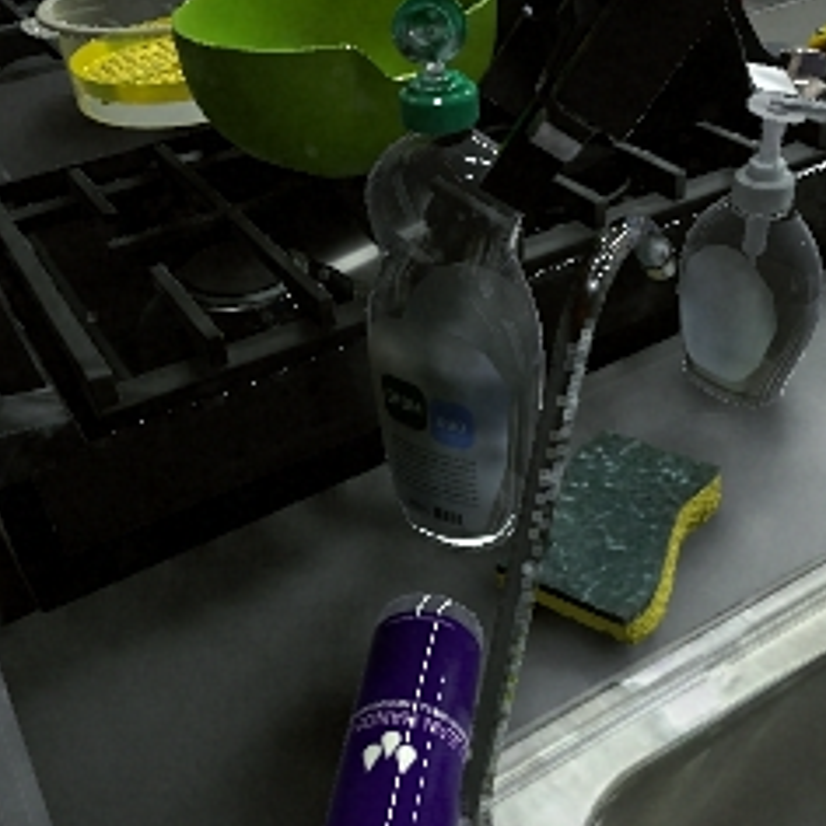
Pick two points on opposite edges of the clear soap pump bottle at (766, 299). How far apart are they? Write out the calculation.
Physical size ≈ 7.9 cm
Edges: (679, 299), (822, 299)
Size in pixels = 822 − 679 = 143 px
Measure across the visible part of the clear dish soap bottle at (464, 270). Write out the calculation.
Physical size ≈ 5.9 cm
Edges: (378, 272), (521, 269)
Size in pixels = √((521 − 378)² + (272 − 269)²) = 143 px
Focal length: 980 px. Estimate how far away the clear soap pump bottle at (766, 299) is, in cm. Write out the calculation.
Depth = focal length × physical size / size in pixels = 980 × 7.9 / 143 = 54.1 cm
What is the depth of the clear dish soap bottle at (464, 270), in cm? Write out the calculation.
Depth = focal length × physical size / size in pixels = 980 × 5.9 / 143 = 40.4 cm
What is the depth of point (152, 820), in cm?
39.4
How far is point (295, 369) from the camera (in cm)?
48.4
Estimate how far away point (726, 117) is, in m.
0.62
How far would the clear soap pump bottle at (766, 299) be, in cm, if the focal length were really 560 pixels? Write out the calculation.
Depth = focal length × physical size / size in pixels = 560 × 7.9 / 143 = 30.9 cm
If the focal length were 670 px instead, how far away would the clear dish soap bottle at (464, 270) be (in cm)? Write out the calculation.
Depth = focal length × physical size / size in pixels = 670 × 5.9 / 143 = 27.6 cm
